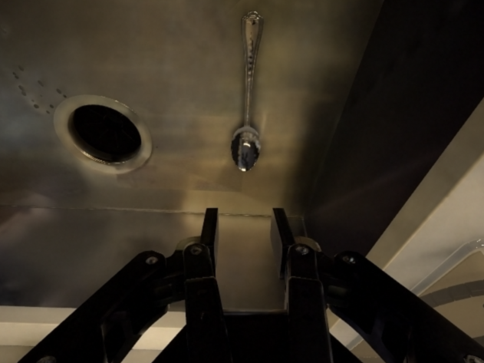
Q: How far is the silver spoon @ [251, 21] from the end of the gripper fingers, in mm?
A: That's about 179 millimetres.
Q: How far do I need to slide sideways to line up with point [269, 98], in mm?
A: Looks like 33 millimetres right.
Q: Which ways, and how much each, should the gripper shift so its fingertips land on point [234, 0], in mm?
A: That's 6 millimetres left, 138 millimetres up and 126 millimetres forward.
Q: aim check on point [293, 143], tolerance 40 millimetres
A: no
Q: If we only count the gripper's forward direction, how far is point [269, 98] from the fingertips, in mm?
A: Point [269, 98]: 159 millimetres.
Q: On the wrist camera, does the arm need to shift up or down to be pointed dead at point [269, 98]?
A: Nudge it up.
